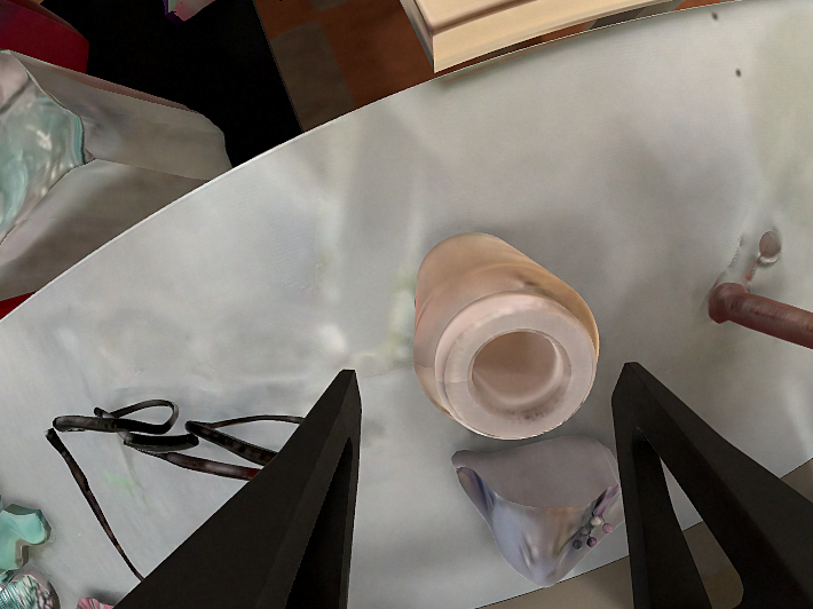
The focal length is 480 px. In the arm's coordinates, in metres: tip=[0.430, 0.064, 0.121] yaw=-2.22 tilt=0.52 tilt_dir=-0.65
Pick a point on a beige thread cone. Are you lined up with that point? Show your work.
Beige thread cone: pixel (516, 360)
Spot straight below the gripper: (468, 307)
Offset right in the picture ~ 0.006 m
Offset up in the picture ~ 0.005 m, ignoring height (the point only appears below the landing spot because of the viewpoint)
Picture right, in the arm's axes = (cos(yaw), sin(yaw)) = (cos(-2.22), sin(-2.22)) = (-0.605, -0.797)
Picture up, in the arm's axes = (-sin(yaw), cos(yaw)) = (0.797, -0.605)
Move = offset right * picture right + offset up * picture up = 0.006 * (-0.605, -0.797) + 0.005 * (0.797, -0.605) = (0.000, -0.008) m
Target = tip + move = (0.430, 0.064) + (0.000, -0.008) = (0.430, 0.056) m
Length of the move = sqrt(0.000**2 + (-0.008)**2) = 0.008 m
Lined up (within 0.02 m)? 0.008 < 0.02, so yes
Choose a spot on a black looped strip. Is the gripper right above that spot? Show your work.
Black looped strip: pixel (255, 456)
Spot straight below the gripper: (468, 307)
Offset right in the picture ~ -0.078 m
Offset up in the picture ~ -0.045 m
Picture right, in the arm's axes = (cos(yaw), sin(yaw)) = (cos(-2.22), sin(-2.22)) = (-0.605, -0.797)
Picture up, in the arm's axes = (-sin(yaw), cos(yaw)) = (0.797, -0.605)
Move = offset right * picture right + offset up * picture up = -0.078 * (-0.605, -0.797) + (-0.045) * (0.797, -0.605) = (0.011, 0.089) m
Target = tip + move = (0.430, 0.064) + (0.011, 0.089) = (0.441, 0.153) m
Length of the move = sqrt(0.011**2 + 0.089**2) = 0.090 m
Lined up (within 0.02 m)? 0.090 >= 0.02, so no
